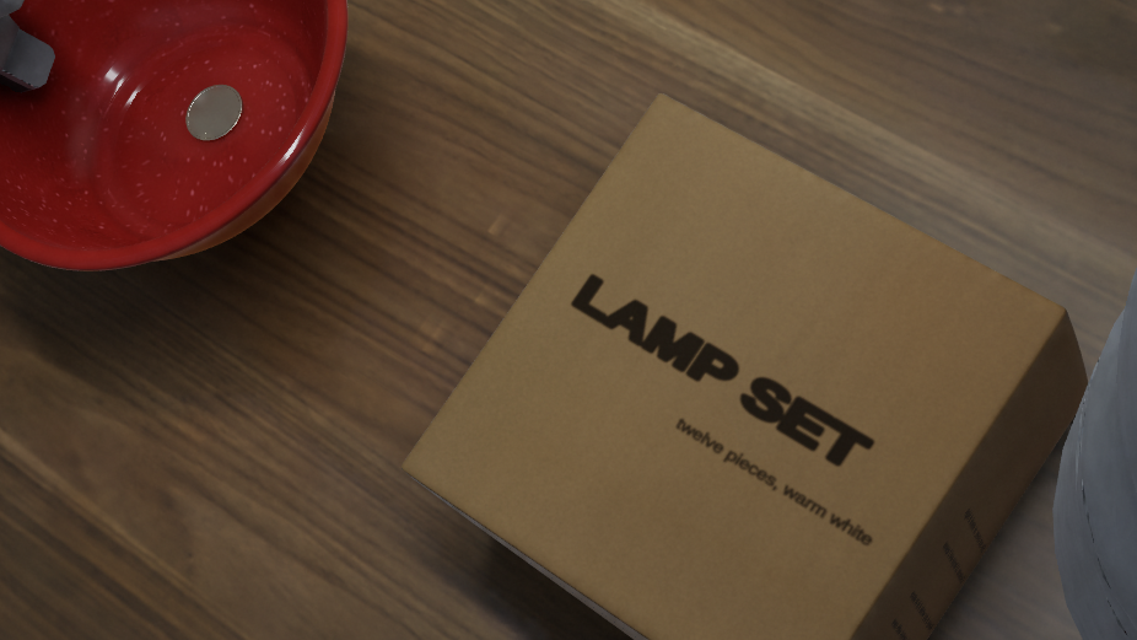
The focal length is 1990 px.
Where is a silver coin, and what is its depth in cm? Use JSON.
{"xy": [213, 102], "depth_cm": 76.7}
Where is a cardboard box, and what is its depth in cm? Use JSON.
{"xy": [716, 343], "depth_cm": 61.6}
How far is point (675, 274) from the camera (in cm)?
63.0
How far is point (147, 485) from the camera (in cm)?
76.6
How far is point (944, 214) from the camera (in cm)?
70.2
